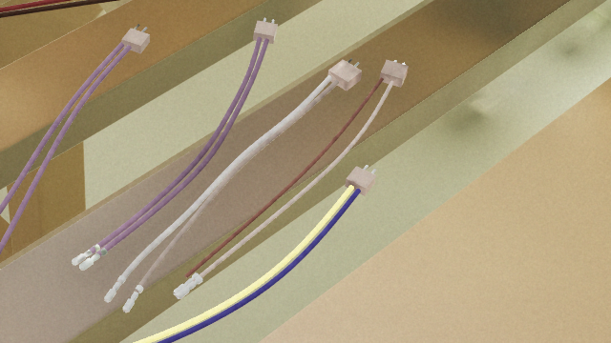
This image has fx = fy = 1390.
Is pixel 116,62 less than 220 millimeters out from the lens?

No.

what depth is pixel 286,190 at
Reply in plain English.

It's 324 millimeters away.

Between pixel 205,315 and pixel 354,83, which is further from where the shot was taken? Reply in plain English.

It would be pixel 354,83.

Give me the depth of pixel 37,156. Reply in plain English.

Roughly 325 millimeters from the viewpoint.

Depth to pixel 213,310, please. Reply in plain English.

Close to 297 millimeters.

